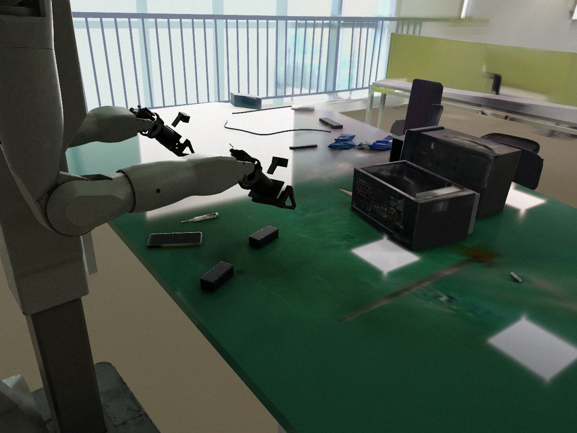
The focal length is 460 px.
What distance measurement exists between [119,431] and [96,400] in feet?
0.484

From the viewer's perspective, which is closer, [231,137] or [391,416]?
[391,416]

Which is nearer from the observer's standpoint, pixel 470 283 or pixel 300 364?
pixel 300 364

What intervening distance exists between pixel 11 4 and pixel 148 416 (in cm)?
122.0

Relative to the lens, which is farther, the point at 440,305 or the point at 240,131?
the point at 240,131

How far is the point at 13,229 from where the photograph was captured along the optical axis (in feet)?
3.312

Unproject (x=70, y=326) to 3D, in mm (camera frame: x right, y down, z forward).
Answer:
(-580, 293, 1220)

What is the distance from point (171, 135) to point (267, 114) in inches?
63.18

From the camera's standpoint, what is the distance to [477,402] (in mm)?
937

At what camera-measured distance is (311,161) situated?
7.410 ft

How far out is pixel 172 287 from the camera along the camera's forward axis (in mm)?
1259

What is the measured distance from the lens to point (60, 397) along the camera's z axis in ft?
4.190

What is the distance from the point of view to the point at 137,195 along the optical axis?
0.945 meters

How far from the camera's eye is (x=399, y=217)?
1637 millimetres

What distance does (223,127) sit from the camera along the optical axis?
276.1 centimetres

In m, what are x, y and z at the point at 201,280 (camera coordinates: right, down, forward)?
(-0.236, 0.174, 1.243)

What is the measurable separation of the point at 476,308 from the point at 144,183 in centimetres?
90.4

